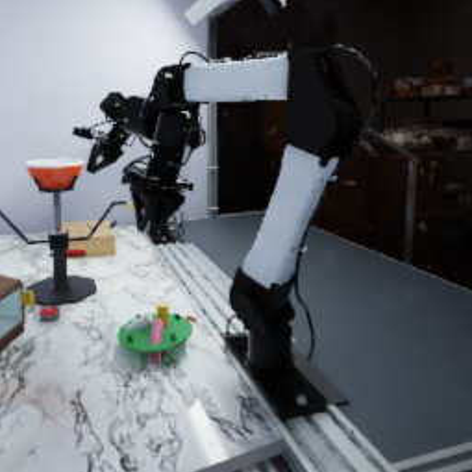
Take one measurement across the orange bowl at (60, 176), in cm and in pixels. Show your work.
Real size ≈ 10.5 cm
Opposite edges: (27, 173), (81, 173)
Size in pixels = 81 − 27 = 54 px
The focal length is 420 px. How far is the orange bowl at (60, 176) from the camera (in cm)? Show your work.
Depth = focal length × real size / size in pixels = 420 × 10.5 / 54 = 81.7 cm
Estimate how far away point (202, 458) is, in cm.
45.8
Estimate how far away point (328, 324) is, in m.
0.76
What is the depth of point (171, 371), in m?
0.62
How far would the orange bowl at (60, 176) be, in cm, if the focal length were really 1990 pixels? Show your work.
Depth = focal length × real size / size in pixels = 1990 × 10.5 / 54 = 386.9 cm
